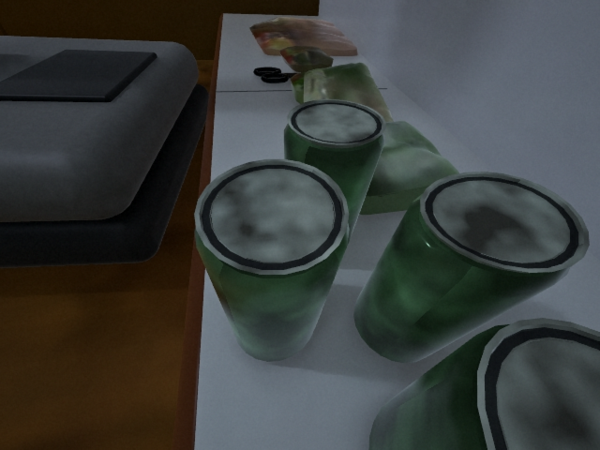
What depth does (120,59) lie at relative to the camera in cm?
40.1

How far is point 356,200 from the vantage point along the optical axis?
0.540ft

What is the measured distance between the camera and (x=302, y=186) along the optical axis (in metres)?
0.106

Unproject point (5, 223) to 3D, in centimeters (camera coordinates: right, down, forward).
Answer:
(-33.2, -0.2, 28.2)

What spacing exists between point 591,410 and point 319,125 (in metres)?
0.147

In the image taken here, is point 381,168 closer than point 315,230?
No

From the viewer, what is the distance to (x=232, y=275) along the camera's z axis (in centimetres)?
8.4

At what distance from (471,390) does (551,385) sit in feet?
0.063

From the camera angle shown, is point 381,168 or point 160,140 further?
point 160,140

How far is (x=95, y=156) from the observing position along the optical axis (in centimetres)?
25.0

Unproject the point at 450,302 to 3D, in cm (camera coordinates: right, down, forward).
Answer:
(6.1, 3.1, 10.2)

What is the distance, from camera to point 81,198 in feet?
0.813

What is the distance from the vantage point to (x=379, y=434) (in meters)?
0.119

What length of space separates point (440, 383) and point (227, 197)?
9.6 centimetres

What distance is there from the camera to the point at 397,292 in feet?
0.389

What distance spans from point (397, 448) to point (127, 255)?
0.327 metres

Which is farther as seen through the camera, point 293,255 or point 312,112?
point 312,112
